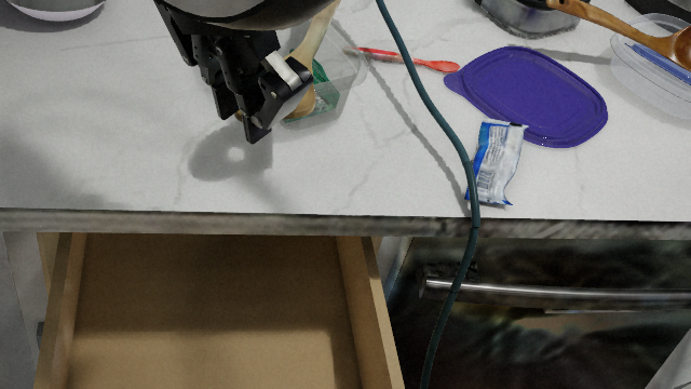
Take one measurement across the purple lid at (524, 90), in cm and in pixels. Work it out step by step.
True span ≈ 17.0 cm
Opposite edges: (474, 59), (595, 134)
Apparent span = sqrt((595 - 474)^2 + (134 - 59)^2) = 142 px
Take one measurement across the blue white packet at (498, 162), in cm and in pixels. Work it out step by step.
True span ≈ 4.5 cm
Opposite edges: (475, 157), (517, 166)
Apparent span = sqrt((517 - 475)^2 + (166 - 157)^2) = 43 px
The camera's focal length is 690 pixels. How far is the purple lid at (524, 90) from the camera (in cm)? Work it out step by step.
Distance = focal length * true span / apparent span = 690 * 17.0 / 142 = 82.6 cm
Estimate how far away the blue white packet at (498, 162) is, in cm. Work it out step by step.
Distance = focal length * true span / apparent span = 690 * 4.5 / 43 = 72.2 cm
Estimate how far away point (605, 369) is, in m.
1.013
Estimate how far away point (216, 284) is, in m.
0.787
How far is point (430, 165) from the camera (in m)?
0.718
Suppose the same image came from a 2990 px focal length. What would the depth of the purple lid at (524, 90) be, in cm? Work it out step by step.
Distance = focal length * true span / apparent span = 2990 * 17.0 / 142 = 358.0 cm
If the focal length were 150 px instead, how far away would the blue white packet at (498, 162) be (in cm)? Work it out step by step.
Distance = focal length * true span / apparent span = 150 * 4.5 / 43 = 15.7 cm
